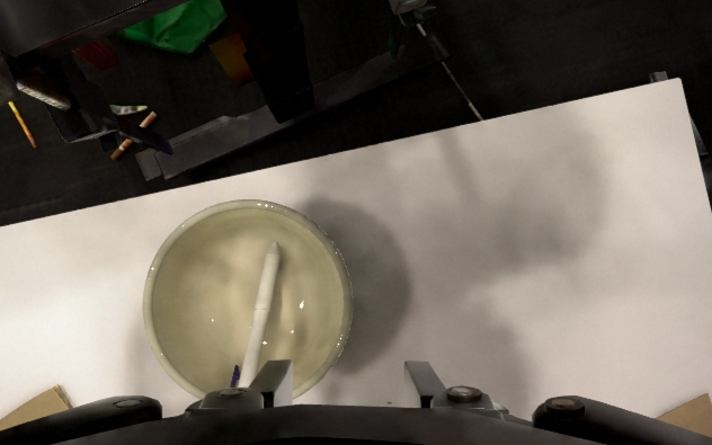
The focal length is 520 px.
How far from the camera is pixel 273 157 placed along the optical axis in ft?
3.622

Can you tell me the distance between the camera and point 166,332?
0.337m

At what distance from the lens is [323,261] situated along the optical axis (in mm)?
363

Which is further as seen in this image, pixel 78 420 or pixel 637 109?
pixel 637 109

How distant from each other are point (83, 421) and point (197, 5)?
1.113 m

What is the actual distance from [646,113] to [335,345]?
0.952ft

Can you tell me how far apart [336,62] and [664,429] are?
3.578 feet

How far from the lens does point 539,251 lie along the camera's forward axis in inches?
15.55

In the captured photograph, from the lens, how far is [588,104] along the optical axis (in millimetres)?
394

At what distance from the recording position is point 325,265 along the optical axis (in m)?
0.364

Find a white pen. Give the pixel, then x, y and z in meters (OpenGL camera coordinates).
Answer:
(254, 347), at (-0.065, -0.079, -0.333)

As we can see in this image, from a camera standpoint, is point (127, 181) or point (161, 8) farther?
point (127, 181)

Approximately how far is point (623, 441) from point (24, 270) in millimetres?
415

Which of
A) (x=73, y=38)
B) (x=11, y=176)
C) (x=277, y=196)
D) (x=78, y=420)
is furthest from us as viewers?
(x=11, y=176)

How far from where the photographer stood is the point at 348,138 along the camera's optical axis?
43.62 inches

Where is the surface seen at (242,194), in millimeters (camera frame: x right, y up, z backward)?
(-85, 21, -388)

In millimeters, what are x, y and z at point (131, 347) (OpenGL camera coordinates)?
(-166, -92, -387)

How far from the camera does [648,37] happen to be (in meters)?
1.123
